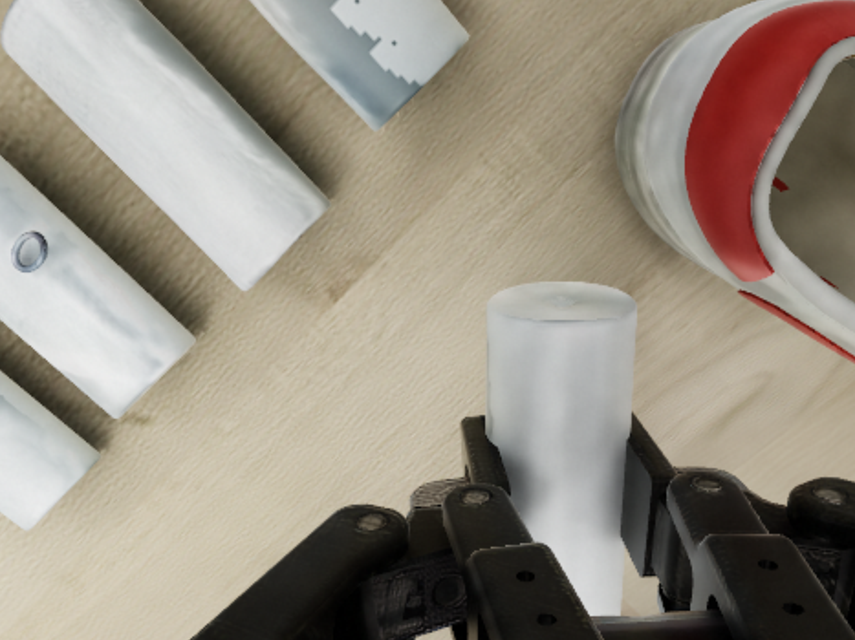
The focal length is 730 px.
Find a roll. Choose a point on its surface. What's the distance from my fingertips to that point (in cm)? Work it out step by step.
Where the fingertips would meet: pixel (541, 449), depth ≈ 17.2 cm
Roll: pixel (97, 86), depth ≈ 16.8 cm
Ahead = object depth - fingertip depth = 16.8 - 17.2 = -0.4 cm
Right of the fingertips ≈ -10.3 cm
Down from the fingertips ≈ -8.4 cm
Straight-line distance = √(ahead² + right² + down²) = √((-0.4)² + (-10.3)² + (-8.4)²) = 13.3 cm
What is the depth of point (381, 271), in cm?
21.3
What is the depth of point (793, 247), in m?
0.194
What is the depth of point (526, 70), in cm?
19.3
